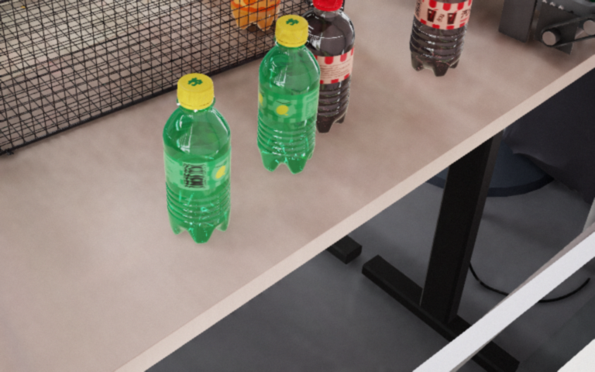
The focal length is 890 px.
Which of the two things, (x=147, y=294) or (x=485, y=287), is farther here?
(x=485, y=287)

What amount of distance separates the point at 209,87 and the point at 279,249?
6.85 inches

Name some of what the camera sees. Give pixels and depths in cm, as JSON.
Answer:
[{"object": "green soda bottle", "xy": [184, 150], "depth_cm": 74.3}, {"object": "cola bottle", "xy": [447, 17], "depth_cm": 98.4}, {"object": "black wire rack", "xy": [238, 63], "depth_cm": 103.5}]

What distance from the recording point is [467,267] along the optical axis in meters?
1.656

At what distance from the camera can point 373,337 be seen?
1.740 metres

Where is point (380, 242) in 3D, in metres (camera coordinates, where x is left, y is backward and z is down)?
(-0.181, -1.939, 0.123)

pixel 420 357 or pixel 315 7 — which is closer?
pixel 315 7

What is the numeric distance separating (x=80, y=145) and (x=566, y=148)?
1.391m

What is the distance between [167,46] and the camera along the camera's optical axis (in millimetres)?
1062

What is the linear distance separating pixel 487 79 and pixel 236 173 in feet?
1.112

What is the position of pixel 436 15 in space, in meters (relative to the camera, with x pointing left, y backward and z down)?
(-0.153, -0.985, -0.187)

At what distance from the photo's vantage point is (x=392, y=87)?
1023 mm

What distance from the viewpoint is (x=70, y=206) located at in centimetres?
84.6

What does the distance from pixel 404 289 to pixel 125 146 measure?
99.5 cm

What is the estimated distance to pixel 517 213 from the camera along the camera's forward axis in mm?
2034

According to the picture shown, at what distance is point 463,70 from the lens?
105.7 cm

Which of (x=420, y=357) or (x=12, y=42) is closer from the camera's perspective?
(x=12, y=42)

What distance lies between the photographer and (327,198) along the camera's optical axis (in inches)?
34.40
